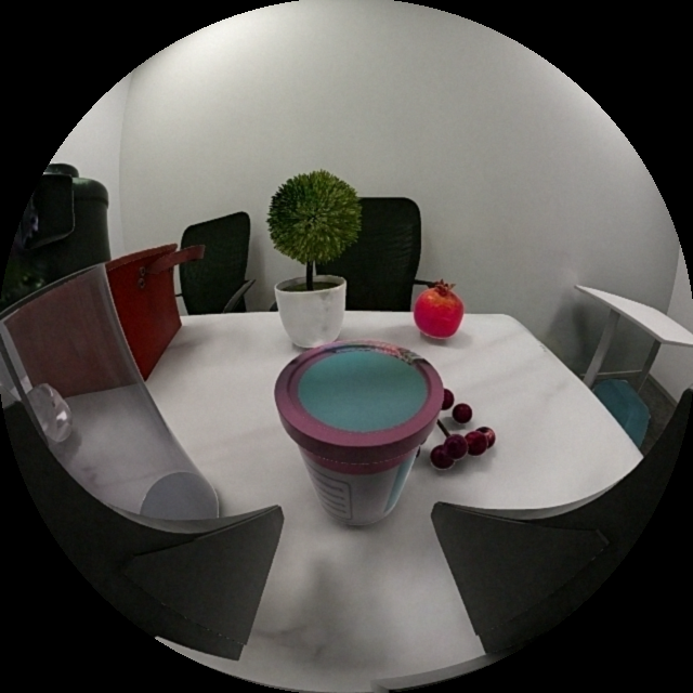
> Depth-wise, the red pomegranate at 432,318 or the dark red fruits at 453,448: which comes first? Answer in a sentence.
Comparing the red pomegranate at 432,318 and the dark red fruits at 453,448, the smaller distance from the camera belongs to the dark red fruits.
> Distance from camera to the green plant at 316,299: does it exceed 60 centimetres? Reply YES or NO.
NO.
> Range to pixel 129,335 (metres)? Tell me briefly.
The camera is separated from pixel 129,335 by 0.225 metres.
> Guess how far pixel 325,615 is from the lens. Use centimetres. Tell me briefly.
Along the camera's viewing axis, pixel 325,615 is 6.9 centimetres out.
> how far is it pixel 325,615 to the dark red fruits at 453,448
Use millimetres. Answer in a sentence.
The actual distance between pixel 325,615 and the dark red fruits at 453,448 is close to 132 millimetres.
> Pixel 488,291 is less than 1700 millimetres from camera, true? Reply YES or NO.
YES.
